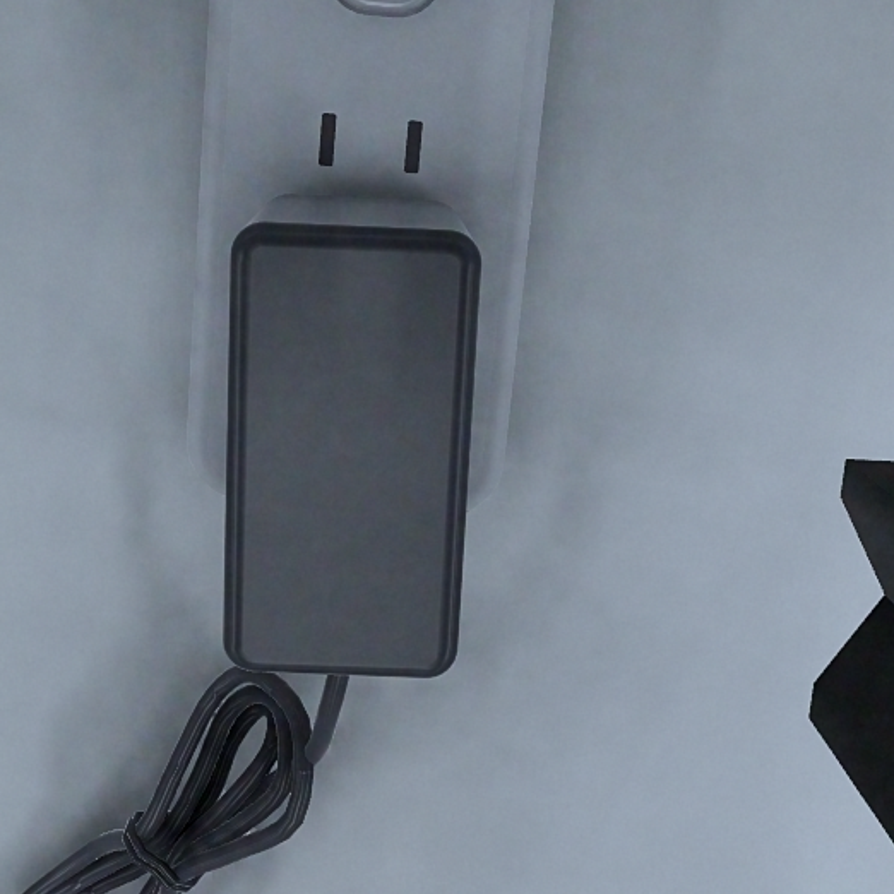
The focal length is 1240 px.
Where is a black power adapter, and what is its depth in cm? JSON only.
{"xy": [309, 547], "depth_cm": 14.8}
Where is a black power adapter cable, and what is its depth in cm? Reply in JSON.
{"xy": [194, 819], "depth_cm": 22.8}
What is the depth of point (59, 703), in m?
0.237
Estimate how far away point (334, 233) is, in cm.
14.1
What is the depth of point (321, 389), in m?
0.144
